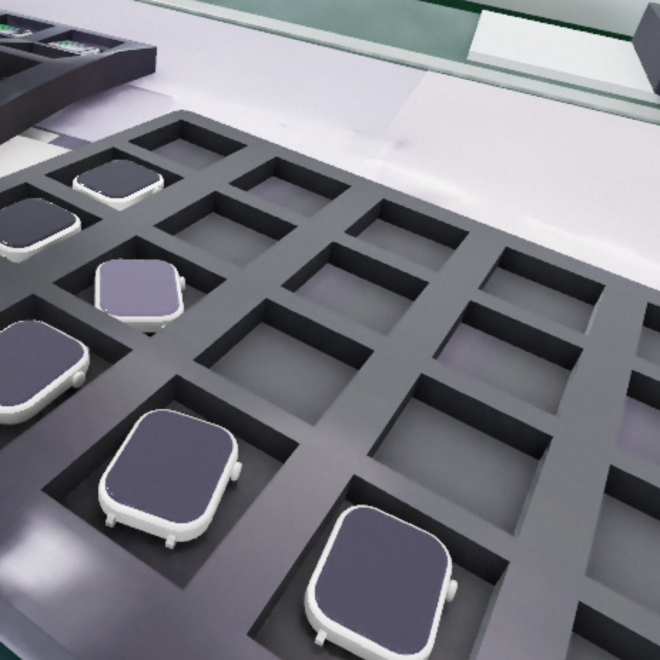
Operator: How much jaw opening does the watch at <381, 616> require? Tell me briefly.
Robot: From the image, the width of the watch at <381, 616> is estimated at 0.036 metres.
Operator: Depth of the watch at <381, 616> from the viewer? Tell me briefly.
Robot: From the lens, the watch at <381, 616> is about 0.184 metres away.
